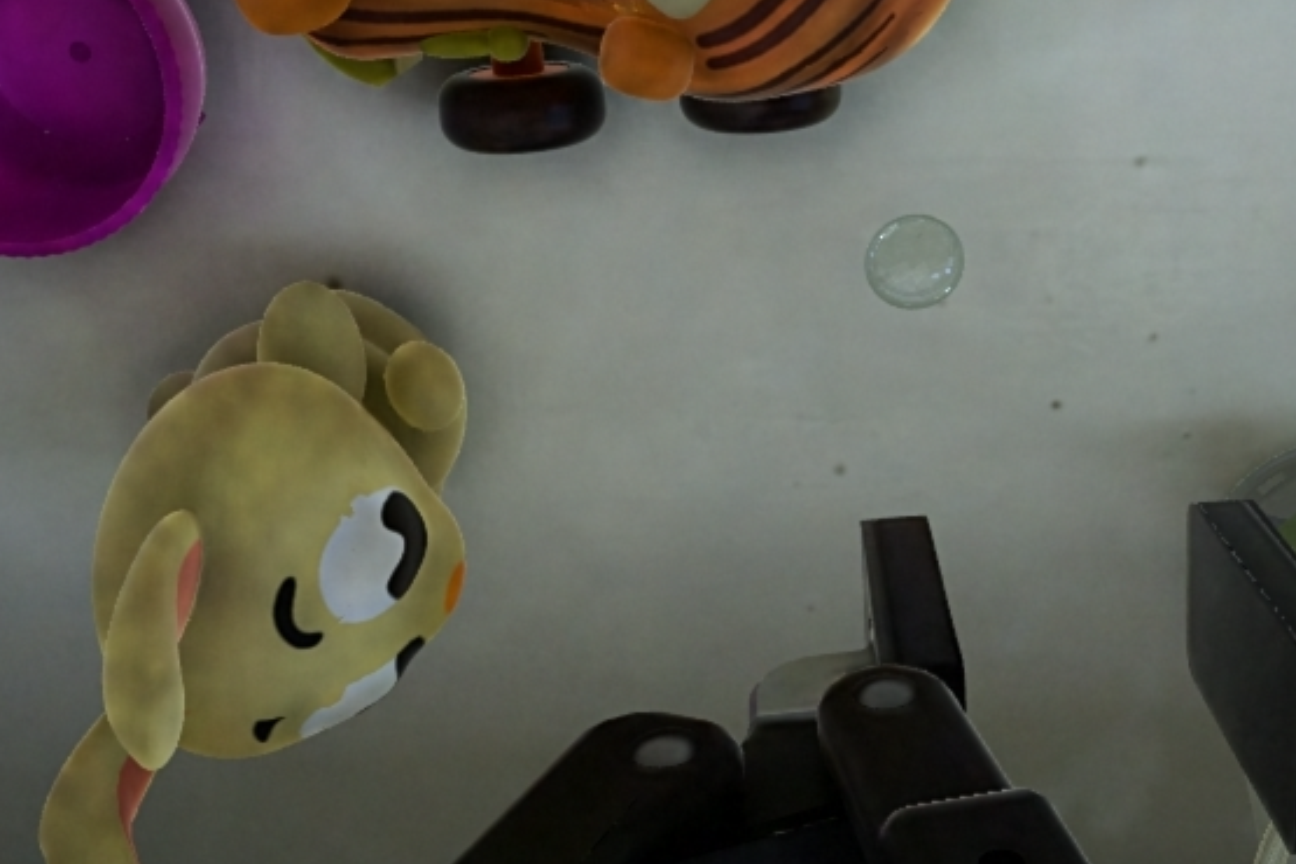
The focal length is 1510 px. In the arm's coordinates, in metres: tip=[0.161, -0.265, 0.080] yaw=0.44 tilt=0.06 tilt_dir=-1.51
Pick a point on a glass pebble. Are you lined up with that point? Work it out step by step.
Glass pebble: pixel (914, 260)
Where the gripper would land: (948, 271)
Offset right in the image ≈ -0.008 m
Offset up in the image ≈ 0.003 m
Image right, in the arm's axes = (cos(yaw), sin(yaw)) = (cos(0.44), sin(0.44)) = (0.905, 0.426)
Image up, in the arm's axes = (-sin(yaw), cos(yaw)) = (-0.426, 0.905)
Move = offset right * image right + offset up * image up = -0.008 * (0.905, 0.426) + 0.003 * (-0.426, 0.905) = (-0.009, -0.001) m
Target = tip + move = (0.161, -0.265) + (-0.009, -0.001) = (0.152, -0.266) m
Length of the move = sqrt((-0.009)^2 + (-0.001)^2) = 0.009 m
Lined up (within 0.02 m)? 0.009 < 0.02, so yes
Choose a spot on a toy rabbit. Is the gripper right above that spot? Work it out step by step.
Toy rabbit: pixel (283, 514)
Where the gripper would land: (948, 271)
Offset right in the image ≈ -0.101 m
Offset up in the image ≈ -0.004 m
Image right, in the arm's axes = (cos(yaw), sin(yaw)) = (cos(0.44), sin(0.44)) = (0.905, 0.426)
Image up, in the arm's axes = (-sin(yaw), cos(yaw)) = (-0.426, 0.905)
Move = offset right * image right + offset up * image up = -0.101 * (0.905, 0.426) + (-0.004) * (-0.426, 0.905) = (-0.090, -0.047) m
Target = tip + move = (0.161, -0.265) + (-0.090, -0.047) = (0.071, -0.312) m
Length of the move = sqrt((-0.090)^2 + (-0.047)^2) = 0.102 m
Lined up (within 0.02 m)? 0.102 >= 0.02, so no
